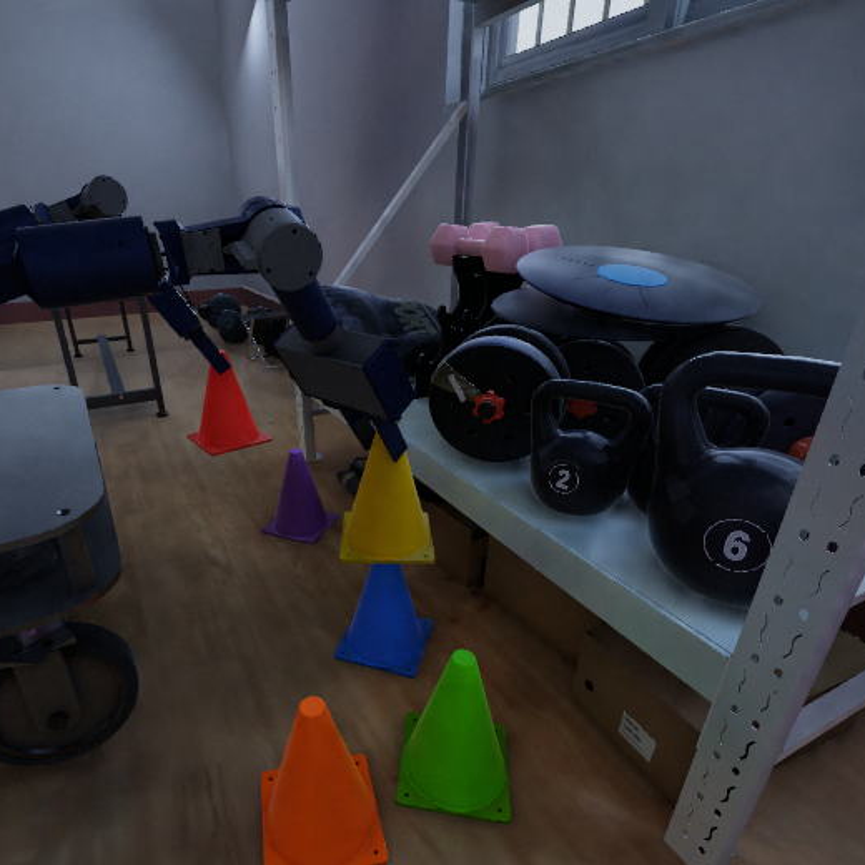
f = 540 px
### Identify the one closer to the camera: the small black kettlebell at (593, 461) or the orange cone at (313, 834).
the orange cone

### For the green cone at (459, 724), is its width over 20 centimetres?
no

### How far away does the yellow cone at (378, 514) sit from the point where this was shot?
approximately 71.4 centimetres

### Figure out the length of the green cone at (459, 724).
approximately 19.0 centimetres

